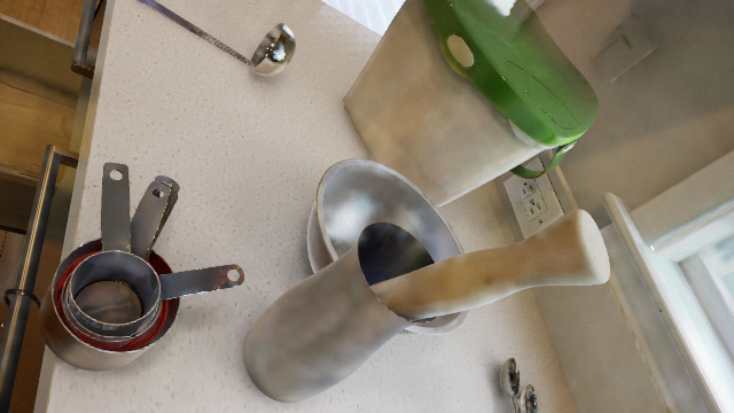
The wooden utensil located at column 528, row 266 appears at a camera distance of thirty-four centimetres.
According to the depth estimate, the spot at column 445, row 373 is sixty-two centimetres from the camera.
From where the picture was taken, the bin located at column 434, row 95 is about sixty-seven centimetres away.
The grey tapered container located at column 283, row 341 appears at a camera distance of forty-three centimetres.
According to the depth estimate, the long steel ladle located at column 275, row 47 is sixty-six centimetres from the camera.
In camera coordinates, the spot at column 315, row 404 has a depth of forty-nine centimetres.
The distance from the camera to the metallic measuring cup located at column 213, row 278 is forty-one centimetres.
